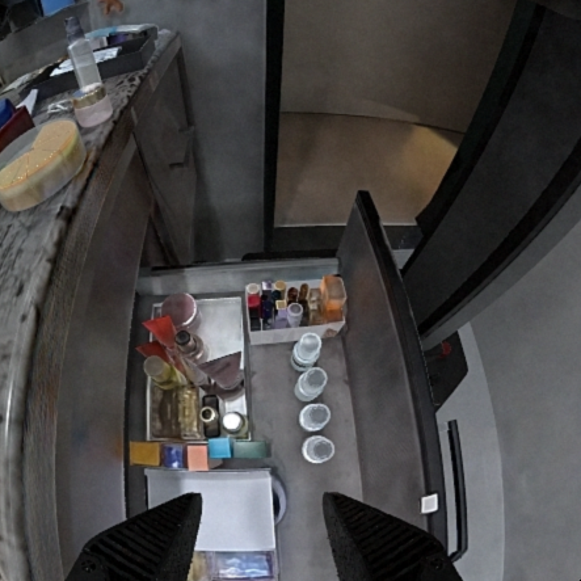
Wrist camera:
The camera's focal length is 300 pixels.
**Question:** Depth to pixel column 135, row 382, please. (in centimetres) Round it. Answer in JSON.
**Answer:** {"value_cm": 46}

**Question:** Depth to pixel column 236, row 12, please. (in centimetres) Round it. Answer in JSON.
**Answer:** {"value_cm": 41}

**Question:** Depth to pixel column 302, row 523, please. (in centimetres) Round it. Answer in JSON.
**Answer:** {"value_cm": 37}

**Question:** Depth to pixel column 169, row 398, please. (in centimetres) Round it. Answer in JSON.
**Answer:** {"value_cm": 40}

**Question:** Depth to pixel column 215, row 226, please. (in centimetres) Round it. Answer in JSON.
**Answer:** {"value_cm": 98}

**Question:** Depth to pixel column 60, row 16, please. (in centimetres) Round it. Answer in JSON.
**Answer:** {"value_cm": 29}

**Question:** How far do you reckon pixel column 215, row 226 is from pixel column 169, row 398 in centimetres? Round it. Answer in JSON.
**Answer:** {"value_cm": 70}

